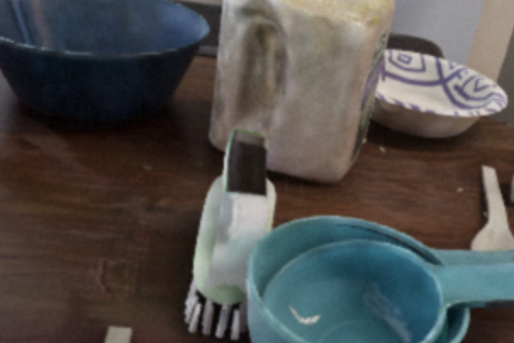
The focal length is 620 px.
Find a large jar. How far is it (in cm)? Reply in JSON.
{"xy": [311, 67], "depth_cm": 39.3}
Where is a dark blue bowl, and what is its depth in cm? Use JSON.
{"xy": [153, 55], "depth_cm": 42.6}
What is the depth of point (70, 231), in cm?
34.6
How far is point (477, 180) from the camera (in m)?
0.470
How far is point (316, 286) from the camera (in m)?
0.299
